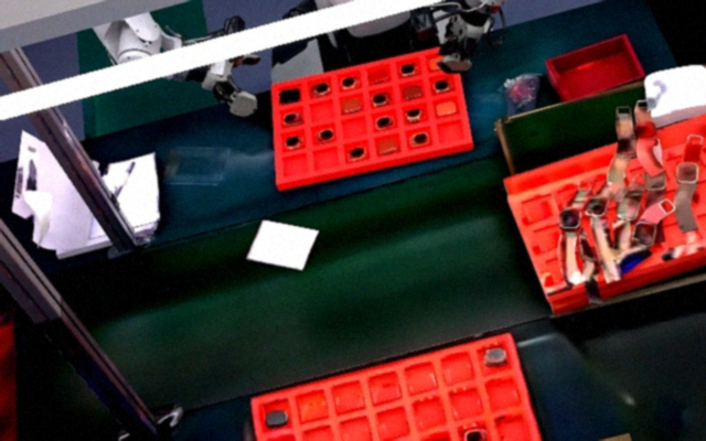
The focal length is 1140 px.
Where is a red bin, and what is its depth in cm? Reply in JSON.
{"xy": [598, 68], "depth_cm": 233.3}
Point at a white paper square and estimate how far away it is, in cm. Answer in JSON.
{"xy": [268, 240], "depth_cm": 225.3}
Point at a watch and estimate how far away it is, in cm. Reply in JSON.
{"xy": [588, 281], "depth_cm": 191.7}
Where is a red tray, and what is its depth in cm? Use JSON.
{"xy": [541, 210], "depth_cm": 206.7}
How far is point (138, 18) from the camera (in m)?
2.13
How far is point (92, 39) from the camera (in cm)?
278.5
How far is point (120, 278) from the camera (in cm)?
227.6
